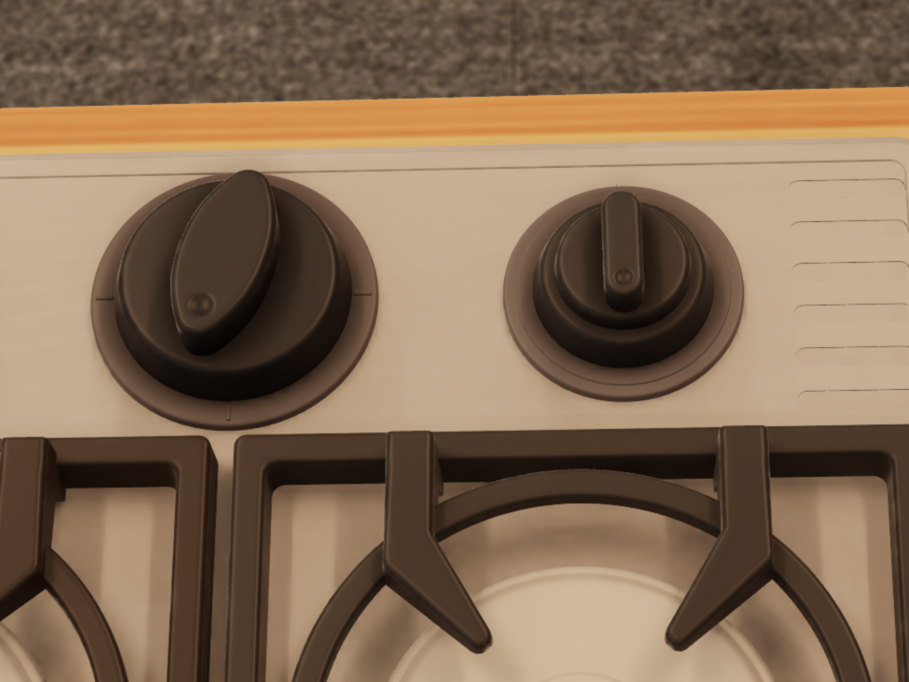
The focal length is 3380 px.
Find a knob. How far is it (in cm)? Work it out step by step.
Pixel: (216, 317)
Edge pixels: (149, 373), (313, 209)
Span in the image = √((313 − 149)² + (373 − 209)²) = 232 px
Real span ≈ 4.7 cm
Distance from the camera = focal length × real span ÷ span in the image = 3380 × 4.7 ÷ 232 = 68.5 cm
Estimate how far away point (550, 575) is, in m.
0.651
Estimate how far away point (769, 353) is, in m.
0.674
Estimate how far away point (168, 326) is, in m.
0.670
